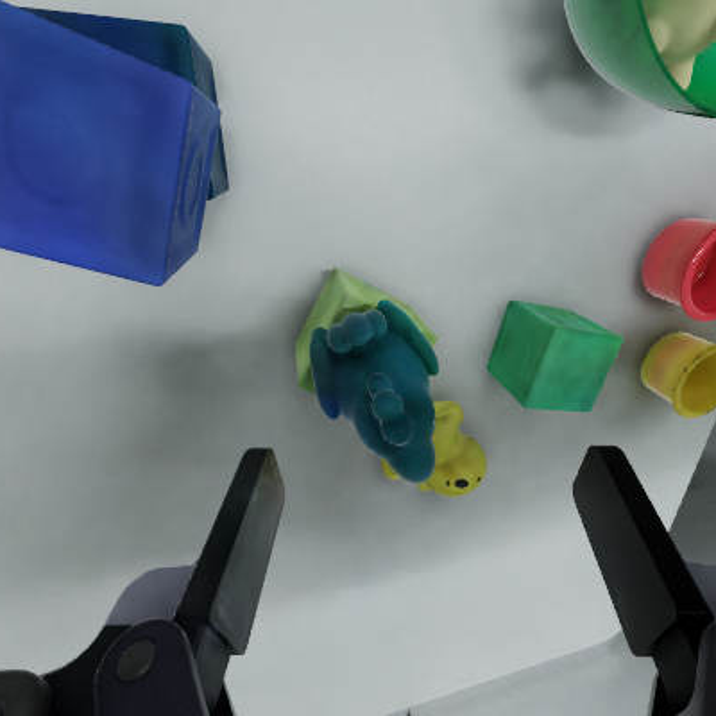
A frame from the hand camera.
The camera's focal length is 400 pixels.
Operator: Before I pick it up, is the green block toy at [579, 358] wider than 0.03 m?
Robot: Yes
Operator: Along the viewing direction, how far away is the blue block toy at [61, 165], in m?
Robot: Somewhere near 0.097 m.
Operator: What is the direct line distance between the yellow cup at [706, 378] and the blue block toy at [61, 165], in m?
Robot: Looks like 0.413 m.
